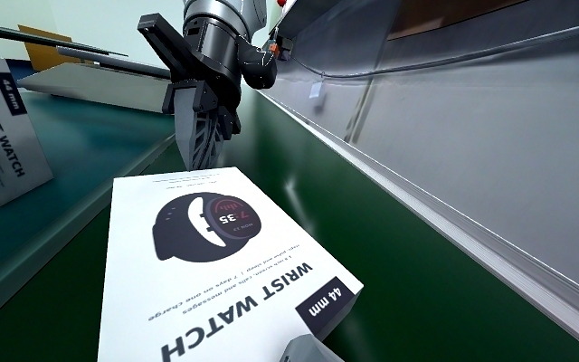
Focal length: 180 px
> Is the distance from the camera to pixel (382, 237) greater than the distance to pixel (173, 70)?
Yes
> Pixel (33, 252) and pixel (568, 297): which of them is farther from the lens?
Pixel (568, 297)
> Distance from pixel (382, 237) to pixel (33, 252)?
Around 11.5 inches
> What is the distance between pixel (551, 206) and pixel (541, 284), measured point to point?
Around 3.3 inches
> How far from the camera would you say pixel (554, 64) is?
Around 7.9 inches
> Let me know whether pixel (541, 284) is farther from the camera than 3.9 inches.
Yes
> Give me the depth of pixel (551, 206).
Around 7.7 inches
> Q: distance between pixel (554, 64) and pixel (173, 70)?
Around 16.2 inches
